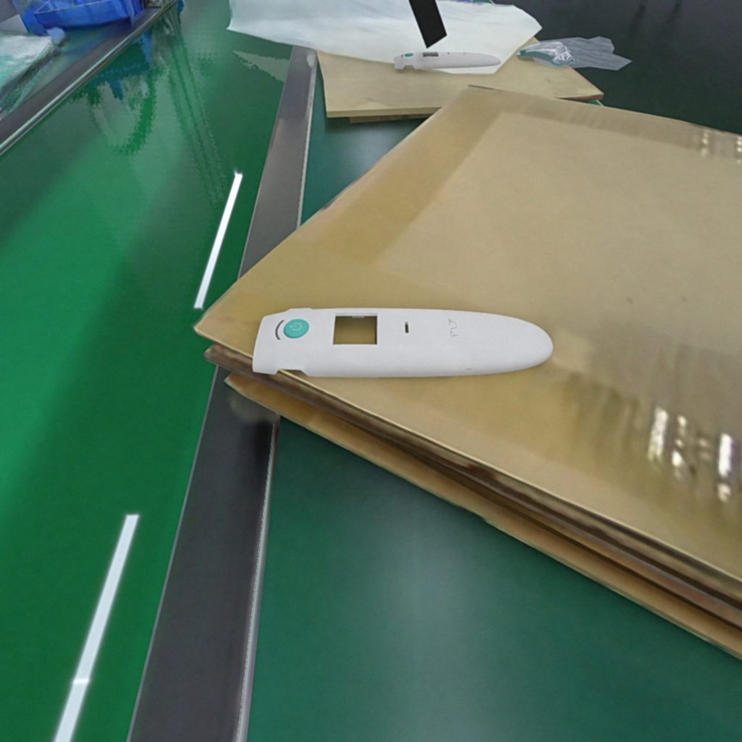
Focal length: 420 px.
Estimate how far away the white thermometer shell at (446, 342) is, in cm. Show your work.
Physical size ≈ 13.4 cm
Edges: (255, 342), (551, 342)
Size in the image = 551 − 255 = 296 px
Depth = focal length × physical size ÷ size in the image = 420 × 13.4 ÷ 296 = 19.0 cm
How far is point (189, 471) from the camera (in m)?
0.22
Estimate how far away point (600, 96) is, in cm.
47.7
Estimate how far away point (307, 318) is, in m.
0.20
